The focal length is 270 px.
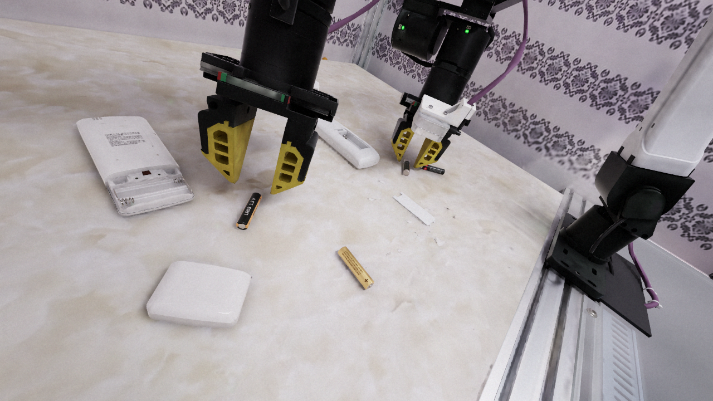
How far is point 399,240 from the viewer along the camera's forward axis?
0.298 m

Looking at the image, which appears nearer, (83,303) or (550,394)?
(83,303)

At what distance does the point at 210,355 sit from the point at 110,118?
0.823 feet

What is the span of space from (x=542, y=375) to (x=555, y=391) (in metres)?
0.013

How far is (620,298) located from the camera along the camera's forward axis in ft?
1.157

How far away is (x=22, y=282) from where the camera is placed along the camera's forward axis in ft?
0.516

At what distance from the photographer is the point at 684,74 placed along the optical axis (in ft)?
0.932

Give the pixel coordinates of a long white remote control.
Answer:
[336,133]

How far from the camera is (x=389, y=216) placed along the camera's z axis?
325 millimetres

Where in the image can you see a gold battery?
(355, 267)

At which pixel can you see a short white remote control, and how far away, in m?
(132,191), 0.221 m

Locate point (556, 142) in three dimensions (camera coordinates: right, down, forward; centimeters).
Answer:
(48.8, -14.1, 65.0)

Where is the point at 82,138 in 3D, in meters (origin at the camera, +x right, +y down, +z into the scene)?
(-0.261, -0.059, 0.253)

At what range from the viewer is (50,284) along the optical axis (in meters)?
0.161

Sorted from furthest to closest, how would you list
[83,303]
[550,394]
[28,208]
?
[550,394] → [28,208] → [83,303]

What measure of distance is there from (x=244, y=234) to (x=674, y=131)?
0.470 meters

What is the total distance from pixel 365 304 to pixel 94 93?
0.386 meters

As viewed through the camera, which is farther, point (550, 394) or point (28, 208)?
point (550, 394)

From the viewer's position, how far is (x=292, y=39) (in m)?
0.178

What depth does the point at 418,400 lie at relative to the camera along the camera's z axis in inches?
7.18
